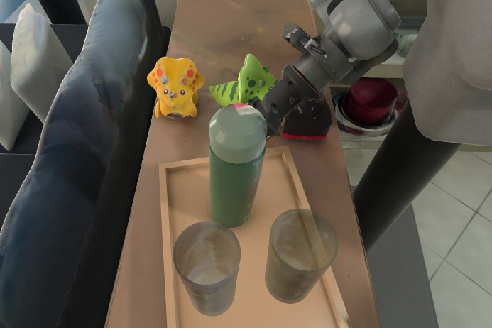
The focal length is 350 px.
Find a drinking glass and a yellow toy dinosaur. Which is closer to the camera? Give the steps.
Drinking glass: at (201, 248), depth ≈ 42.4 cm
Yellow toy dinosaur: at (177, 96), depth ≈ 63.8 cm
Depths: 42.4 < 63.8
Answer: drinking glass
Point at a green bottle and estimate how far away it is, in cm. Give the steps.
Position in the image: (231, 199)
Edges: (209, 184), (258, 186)
Apparent span = √((258 − 209)² + (186 − 184)²) = 49 px
Real span ≈ 6.4 cm
Distance = focal length × real span ÷ apparent span = 350 × 6.4 ÷ 49 = 45.7 cm
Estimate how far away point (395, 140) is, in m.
0.738
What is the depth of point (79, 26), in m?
1.836
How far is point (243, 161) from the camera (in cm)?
39.0
